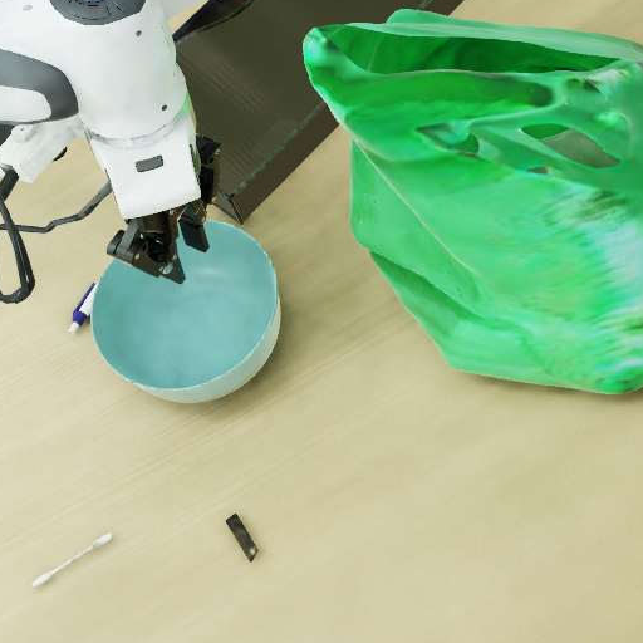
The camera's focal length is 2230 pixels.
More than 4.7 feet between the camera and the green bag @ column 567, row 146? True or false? true
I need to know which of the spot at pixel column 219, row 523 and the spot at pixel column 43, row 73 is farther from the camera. the spot at pixel column 219, row 523
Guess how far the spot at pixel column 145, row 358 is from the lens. 6.6 feet
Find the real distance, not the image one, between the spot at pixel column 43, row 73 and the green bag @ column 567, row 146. 1.5 feet
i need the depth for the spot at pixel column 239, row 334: 6.6 feet
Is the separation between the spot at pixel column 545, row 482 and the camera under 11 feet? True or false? true
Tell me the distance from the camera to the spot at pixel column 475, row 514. 6.2 feet
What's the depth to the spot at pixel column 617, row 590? 6.0 feet
